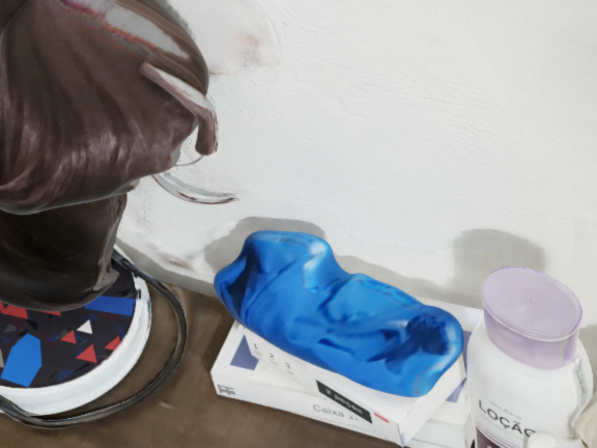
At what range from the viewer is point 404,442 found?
1385 millimetres

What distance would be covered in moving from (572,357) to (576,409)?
0.038 metres

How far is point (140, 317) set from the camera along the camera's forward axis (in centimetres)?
148.9

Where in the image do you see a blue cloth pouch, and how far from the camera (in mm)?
(399, 356), 1364 mm

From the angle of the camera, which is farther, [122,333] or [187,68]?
[122,333]

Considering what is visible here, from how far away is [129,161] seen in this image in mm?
1246

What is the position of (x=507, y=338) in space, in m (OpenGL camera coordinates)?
(0.122, -0.067, -1.282)

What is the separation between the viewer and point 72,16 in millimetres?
1219

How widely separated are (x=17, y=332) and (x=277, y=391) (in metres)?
0.186

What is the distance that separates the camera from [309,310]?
1.396 m

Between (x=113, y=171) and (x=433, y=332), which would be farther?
(x=433, y=332)

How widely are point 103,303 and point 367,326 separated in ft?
0.681

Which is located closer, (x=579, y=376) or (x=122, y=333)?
(x=579, y=376)

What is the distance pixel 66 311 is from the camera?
4.894ft

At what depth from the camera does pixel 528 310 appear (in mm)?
1267

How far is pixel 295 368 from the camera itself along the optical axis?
1417 millimetres

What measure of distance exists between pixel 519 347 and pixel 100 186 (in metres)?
0.262

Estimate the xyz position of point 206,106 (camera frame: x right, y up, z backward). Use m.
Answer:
(-0.052, 0.067, -1.245)
